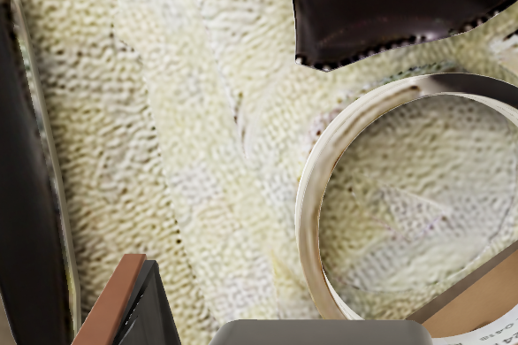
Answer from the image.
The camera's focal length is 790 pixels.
Prompt: What's the left-right separation from the fingertips to the black handled knife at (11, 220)? Report lengths in cm. Positive means right.
Response: -10.1

Prompt: How far forward, along the gripper's axis, is the black handled knife from the tips of the jaws? Report lengths in cm.
Response: 7.0

Prompt: Ignoring left-right and up-down, how far ahead of the fingers along the gripper's pointing direction is the surface at (1, 33)? Report lengths in cm.
Response: 9.2

Prompt: In the photo, does the surface at (216, 19) appear to the left of the hand?
Response: Yes.

Prompt: From the jaws, how far left or right is the surface at (1, 33)? Report lengths in cm. Use signs: + is right.
Response: -9.9

Prompt: Tool tip moves 18 cm along its heading. Still short of the surface at (216, 19) afterwards?
Response: No.

